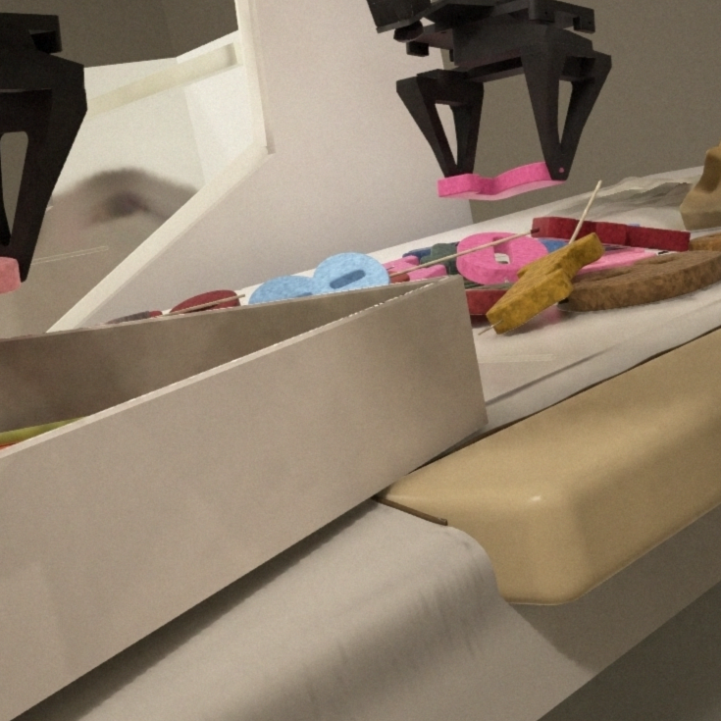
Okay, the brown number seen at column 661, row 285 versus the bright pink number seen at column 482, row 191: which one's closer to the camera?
brown number
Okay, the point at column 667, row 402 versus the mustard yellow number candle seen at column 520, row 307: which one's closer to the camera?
point at column 667, row 402
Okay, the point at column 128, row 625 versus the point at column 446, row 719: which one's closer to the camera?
point at column 128, row 625
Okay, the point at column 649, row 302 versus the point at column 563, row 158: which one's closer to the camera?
point at column 649, row 302
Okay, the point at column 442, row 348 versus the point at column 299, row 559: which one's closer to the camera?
point at column 299, row 559
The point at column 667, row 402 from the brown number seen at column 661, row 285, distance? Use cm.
18.0
